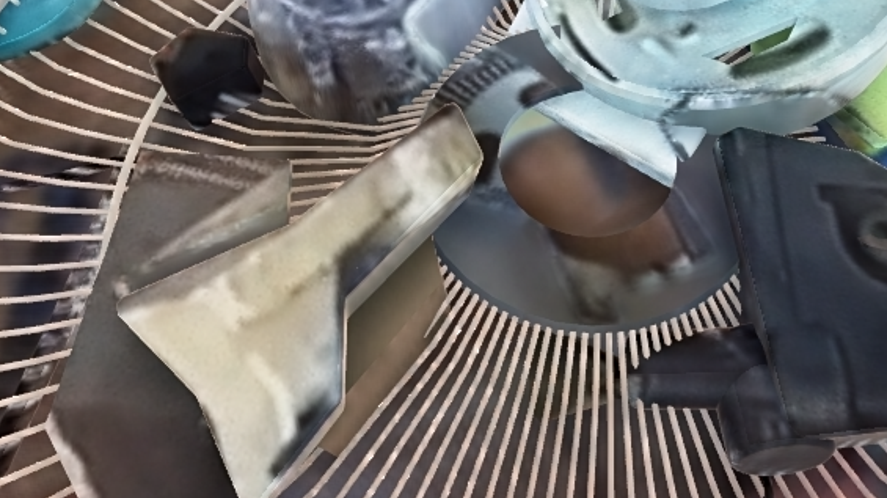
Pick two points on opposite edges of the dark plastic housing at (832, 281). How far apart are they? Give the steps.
Real size ≈ 8.1 cm
Endpoints: (746, 474), (884, 166)
Apparent size = sqrt((884 - 746)^2 + (474 - 166)^2) = 338 px
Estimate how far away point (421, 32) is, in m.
0.178
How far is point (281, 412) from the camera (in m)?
0.111
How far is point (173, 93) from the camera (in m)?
0.182
